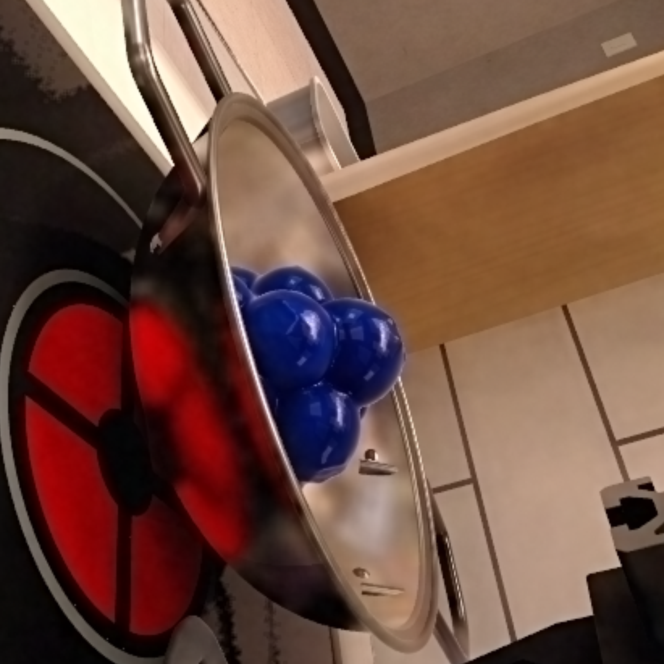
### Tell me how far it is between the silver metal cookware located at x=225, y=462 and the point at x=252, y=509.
0.007 m

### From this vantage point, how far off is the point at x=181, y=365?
0.124 m

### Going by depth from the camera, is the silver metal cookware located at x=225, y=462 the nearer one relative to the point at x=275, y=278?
yep

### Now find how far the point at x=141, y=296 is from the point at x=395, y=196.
0.108 m

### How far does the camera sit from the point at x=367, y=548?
0.184 m

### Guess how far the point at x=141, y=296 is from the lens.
0.134 m

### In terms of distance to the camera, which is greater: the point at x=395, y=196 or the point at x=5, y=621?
the point at x=395, y=196

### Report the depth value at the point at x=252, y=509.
0.124 m

